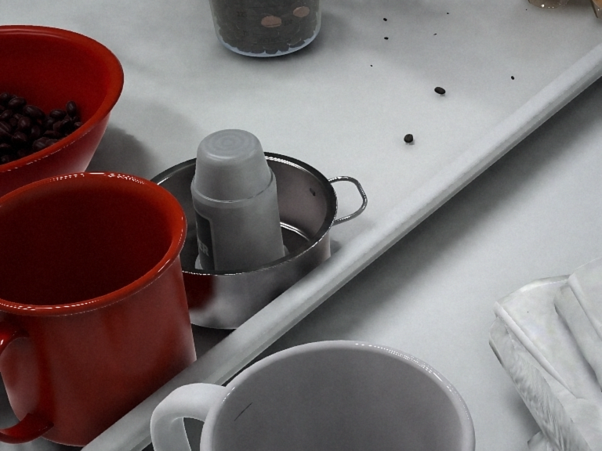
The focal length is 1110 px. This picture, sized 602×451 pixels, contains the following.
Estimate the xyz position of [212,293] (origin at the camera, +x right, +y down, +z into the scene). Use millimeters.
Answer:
(-39, 30, 492)

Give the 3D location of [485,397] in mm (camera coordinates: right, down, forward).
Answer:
(78, 73, 473)

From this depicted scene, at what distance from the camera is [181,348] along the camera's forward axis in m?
0.46

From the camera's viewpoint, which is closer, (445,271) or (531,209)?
(445,271)

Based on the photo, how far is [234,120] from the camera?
25.90 inches

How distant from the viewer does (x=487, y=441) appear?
1.488 feet

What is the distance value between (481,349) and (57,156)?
0.742 feet

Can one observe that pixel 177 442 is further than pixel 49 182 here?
No

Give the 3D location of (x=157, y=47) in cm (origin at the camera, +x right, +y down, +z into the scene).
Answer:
(-9.5, -11.8, 74.0)

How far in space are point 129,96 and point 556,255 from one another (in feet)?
0.94

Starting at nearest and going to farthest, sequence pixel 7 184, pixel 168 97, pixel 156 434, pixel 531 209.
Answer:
pixel 156 434 < pixel 7 184 < pixel 531 209 < pixel 168 97

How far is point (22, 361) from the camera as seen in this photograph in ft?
1.41

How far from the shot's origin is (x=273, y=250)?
0.52 metres

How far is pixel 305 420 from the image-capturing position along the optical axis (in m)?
0.38

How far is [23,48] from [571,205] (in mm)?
324

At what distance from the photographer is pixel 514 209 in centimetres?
57.9

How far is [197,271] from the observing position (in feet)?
1.58

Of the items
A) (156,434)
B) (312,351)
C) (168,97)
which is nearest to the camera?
(312,351)

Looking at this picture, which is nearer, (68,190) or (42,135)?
(68,190)

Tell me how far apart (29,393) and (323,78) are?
12.60 inches

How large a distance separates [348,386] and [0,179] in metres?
0.24

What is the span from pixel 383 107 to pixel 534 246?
148mm

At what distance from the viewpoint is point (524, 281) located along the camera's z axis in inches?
20.97
